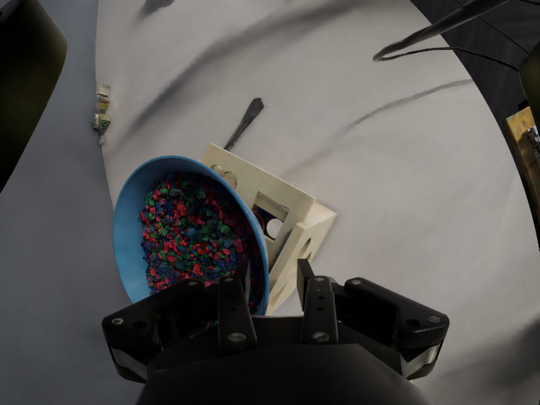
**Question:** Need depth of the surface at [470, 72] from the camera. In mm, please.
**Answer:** around 973mm

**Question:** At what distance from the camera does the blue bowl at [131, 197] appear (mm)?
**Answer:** around 219mm

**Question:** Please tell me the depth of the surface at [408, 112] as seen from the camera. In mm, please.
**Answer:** around 281mm

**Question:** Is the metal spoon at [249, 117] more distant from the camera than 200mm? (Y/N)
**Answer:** Y

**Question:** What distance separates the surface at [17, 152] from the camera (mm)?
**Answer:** around 11mm

